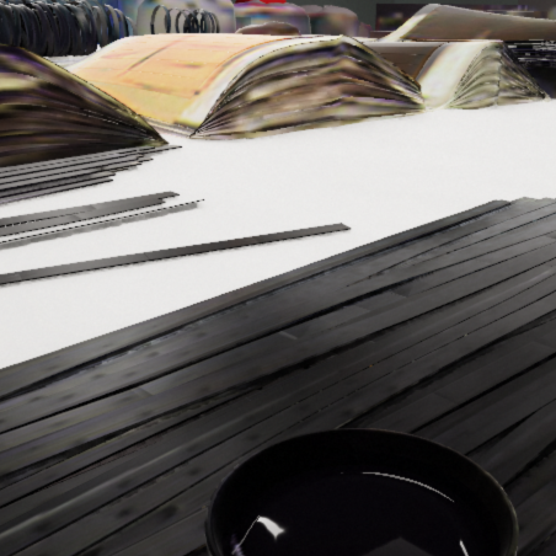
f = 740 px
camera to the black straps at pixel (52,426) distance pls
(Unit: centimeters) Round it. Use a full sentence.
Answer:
The camera sees the black straps at pixel (52,426) at a depth of 26 centimeters.
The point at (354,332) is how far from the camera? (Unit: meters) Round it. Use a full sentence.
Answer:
The range from the camera to the point at (354,332) is 0.33 meters.
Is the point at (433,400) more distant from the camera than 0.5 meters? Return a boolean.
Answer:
False
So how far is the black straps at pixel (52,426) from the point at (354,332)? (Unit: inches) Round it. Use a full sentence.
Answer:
Going straight from the black straps at pixel (52,426) to the point at (354,332) covers 5 inches.
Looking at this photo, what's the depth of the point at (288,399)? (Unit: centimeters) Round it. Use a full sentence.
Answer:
The point at (288,399) appears at a camera distance of 27 centimeters.
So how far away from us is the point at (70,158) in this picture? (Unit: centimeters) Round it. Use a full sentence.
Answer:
The camera is separated from the point at (70,158) by 73 centimeters.
